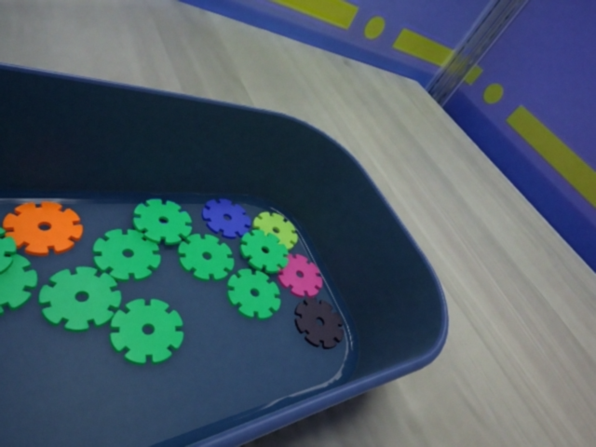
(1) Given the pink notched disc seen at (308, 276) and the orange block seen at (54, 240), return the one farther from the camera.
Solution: the pink notched disc
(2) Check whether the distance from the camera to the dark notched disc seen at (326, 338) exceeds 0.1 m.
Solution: yep
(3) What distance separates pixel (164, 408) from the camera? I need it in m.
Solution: about 0.166 m
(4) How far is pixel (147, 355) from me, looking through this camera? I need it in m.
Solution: about 0.176 m
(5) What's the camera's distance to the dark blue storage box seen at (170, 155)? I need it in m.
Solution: about 0.227 m
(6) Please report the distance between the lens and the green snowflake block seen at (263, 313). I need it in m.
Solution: about 0.219 m
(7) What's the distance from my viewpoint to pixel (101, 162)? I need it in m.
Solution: about 0.210 m
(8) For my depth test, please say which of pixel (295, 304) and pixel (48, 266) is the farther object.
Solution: pixel (295, 304)
